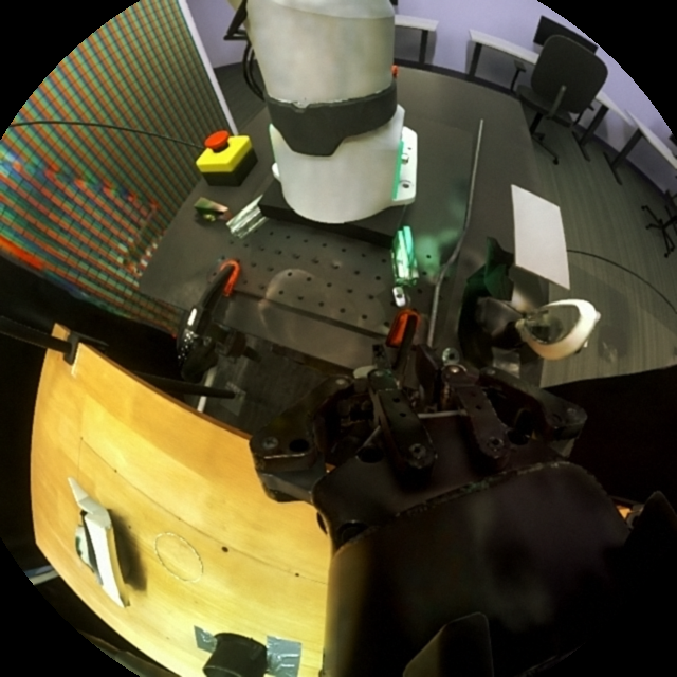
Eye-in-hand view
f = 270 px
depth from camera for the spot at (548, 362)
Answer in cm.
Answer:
Its depth is about 107.6 centimeters.
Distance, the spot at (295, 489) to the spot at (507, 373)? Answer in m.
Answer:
About 0.106 meters, straight-line.
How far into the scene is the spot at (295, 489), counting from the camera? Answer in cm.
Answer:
The depth is 7.5 centimeters.
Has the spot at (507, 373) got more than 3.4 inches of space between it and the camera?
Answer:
yes
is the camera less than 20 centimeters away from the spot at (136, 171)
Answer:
no
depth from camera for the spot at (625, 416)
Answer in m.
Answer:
I'd say 0.319 meters.
